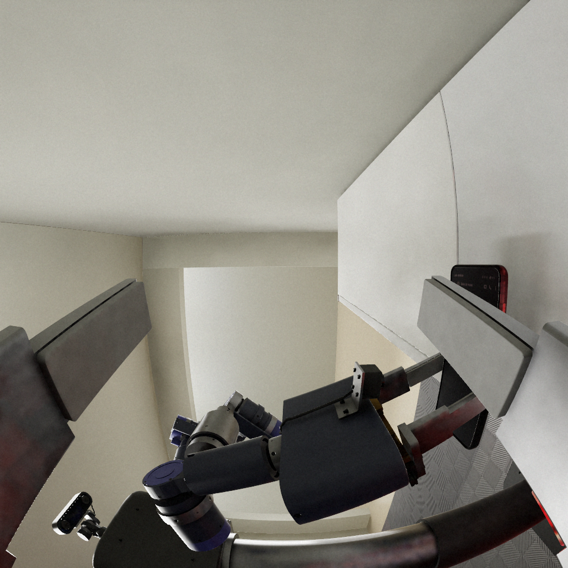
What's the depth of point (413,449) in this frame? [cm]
14.8
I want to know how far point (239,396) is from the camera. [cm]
56.0
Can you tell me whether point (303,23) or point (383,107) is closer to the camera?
point (303,23)
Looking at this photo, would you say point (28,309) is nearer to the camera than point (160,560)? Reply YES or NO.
NO
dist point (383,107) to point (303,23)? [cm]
23.6
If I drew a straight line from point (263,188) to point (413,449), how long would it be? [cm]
99.5
